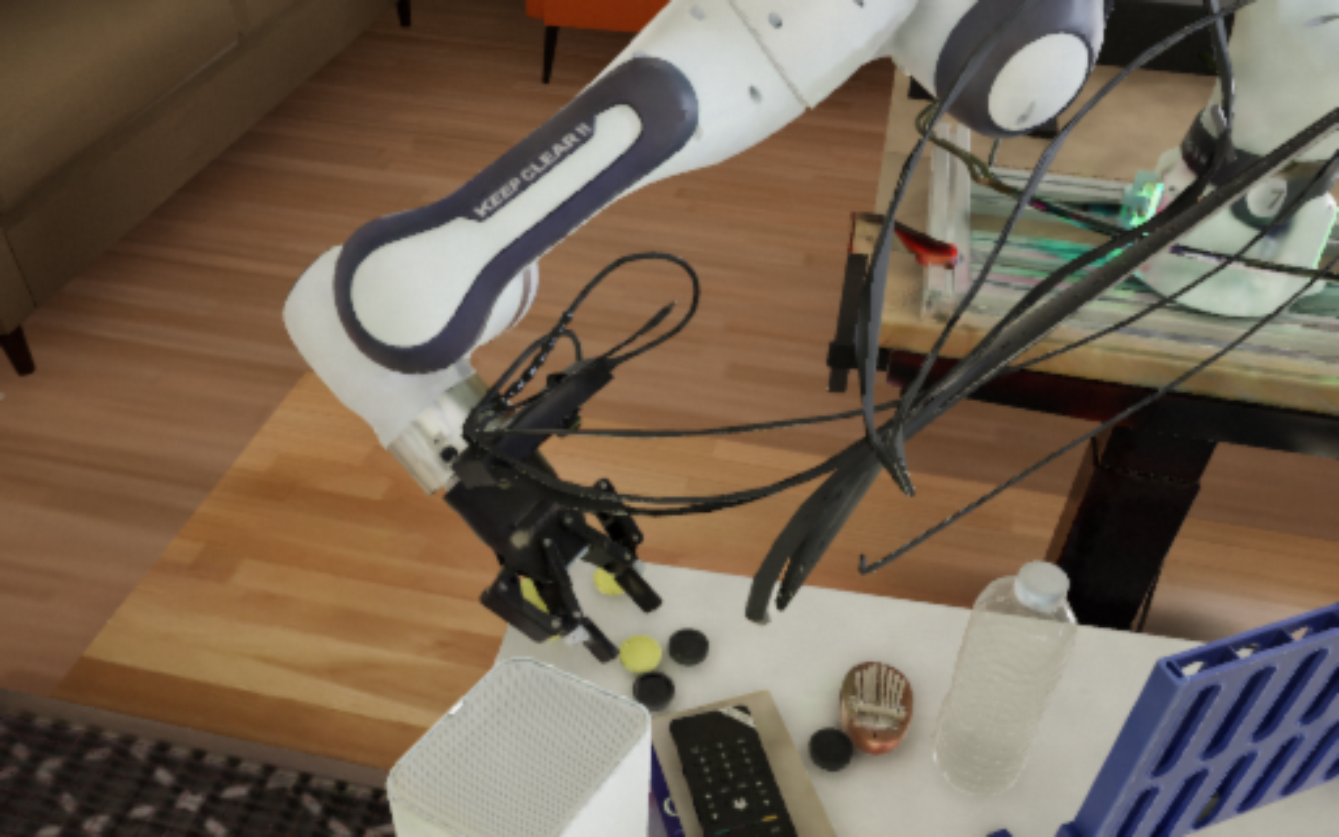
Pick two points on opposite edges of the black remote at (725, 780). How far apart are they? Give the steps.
Real size ≈ 5.5 cm
Endpoints: (691, 792), (769, 766)
Size in the image = sqrt((769 - 691)^2 + (792 - 766)^2) = 82 px
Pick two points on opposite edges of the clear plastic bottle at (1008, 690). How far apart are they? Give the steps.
Real size ≈ 6.0 cm
Endpoints: (953, 672), (1048, 703)
Size in the image = sqrt((1048 - 953)^2 + (703 - 672)^2) = 100 px
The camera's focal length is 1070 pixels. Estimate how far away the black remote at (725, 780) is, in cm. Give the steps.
Distance = focal length * real size / size in the image = 1070 * 5.5 / 82 = 71.8 cm
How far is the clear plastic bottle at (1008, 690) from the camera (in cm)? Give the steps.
Distance = focal length * real size / size in the image = 1070 * 6.0 / 100 = 64.2 cm
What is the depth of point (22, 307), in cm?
196.7
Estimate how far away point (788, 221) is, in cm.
257.0
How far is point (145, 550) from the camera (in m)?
1.714
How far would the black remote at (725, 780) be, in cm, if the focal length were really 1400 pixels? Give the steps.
Distance = focal length * real size / size in the image = 1400 * 5.5 / 82 = 93.9 cm
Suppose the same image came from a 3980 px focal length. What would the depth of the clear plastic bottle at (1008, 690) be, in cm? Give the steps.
Distance = focal length * real size / size in the image = 3980 * 6.0 / 100 = 238.8 cm
